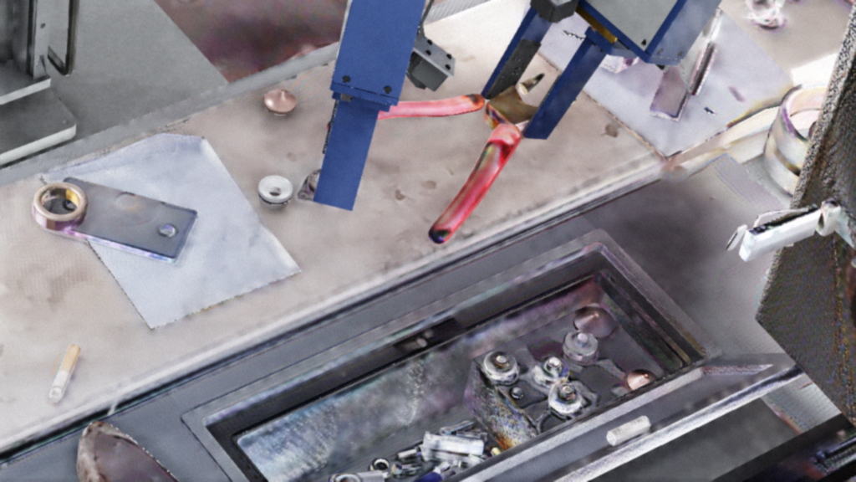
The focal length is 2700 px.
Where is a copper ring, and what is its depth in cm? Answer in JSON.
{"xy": [44, 218], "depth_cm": 190.9}
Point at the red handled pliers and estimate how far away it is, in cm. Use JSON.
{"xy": [515, 117], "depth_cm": 190.6}
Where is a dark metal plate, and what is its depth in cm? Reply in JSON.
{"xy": [104, 221], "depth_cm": 192.9}
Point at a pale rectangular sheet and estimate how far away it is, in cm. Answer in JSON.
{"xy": [214, 248], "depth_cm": 193.2}
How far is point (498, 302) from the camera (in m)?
1.98
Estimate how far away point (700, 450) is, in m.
1.90
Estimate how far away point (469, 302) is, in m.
1.97
